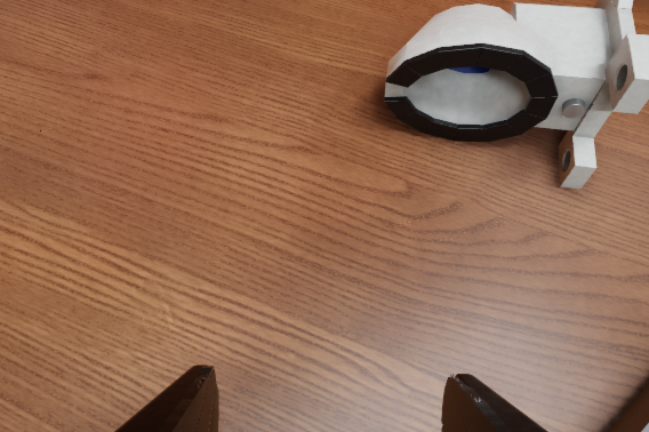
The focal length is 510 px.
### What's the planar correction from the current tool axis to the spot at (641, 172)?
23.9 cm right / 5.4 cm down

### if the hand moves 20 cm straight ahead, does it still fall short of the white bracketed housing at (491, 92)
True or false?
true

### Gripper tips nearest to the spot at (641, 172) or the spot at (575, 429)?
the spot at (575, 429)

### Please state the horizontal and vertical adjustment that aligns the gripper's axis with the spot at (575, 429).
15.2 cm right / 17.0 cm down

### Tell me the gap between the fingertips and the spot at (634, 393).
30.4 cm

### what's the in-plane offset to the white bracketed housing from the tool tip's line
12.4 cm right / 0.3 cm up

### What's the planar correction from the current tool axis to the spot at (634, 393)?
19.3 cm right / 15.7 cm down

